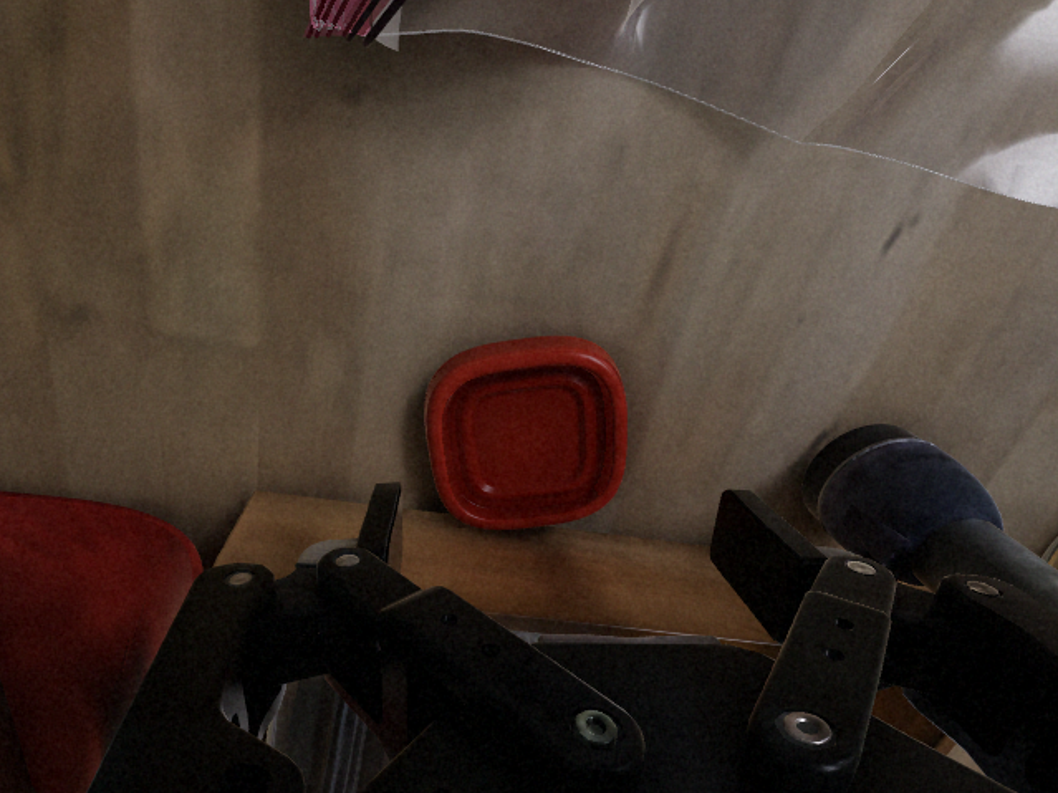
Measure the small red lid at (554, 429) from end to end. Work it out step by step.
Physical size ≈ 6.6 cm
Opposite edges: (427, 445), (627, 420)
Size in pixels = √((627 − 427)² + (445 − 420)²) = 202 px
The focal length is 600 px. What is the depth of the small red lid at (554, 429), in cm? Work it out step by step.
Distance from the camera = focal length × physical size ÷ size in pixels = 600 × 6.6 ÷ 202 = 19.6 cm
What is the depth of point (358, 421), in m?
0.206
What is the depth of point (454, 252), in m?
0.179
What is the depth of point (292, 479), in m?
0.217
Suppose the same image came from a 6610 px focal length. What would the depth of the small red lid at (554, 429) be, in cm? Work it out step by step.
Distance from the camera = focal length × physical size ÷ size in pixels = 6610 × 6.6 ÷ 202 = 216.0 cm
